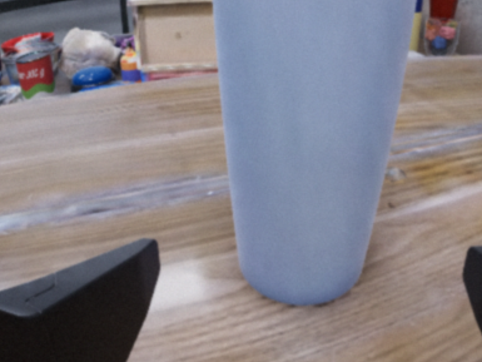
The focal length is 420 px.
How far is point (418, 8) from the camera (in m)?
0.931
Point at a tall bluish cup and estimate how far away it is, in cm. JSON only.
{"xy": [311, 8], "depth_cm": 12.7}
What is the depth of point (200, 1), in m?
0.543
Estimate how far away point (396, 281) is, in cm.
22.0
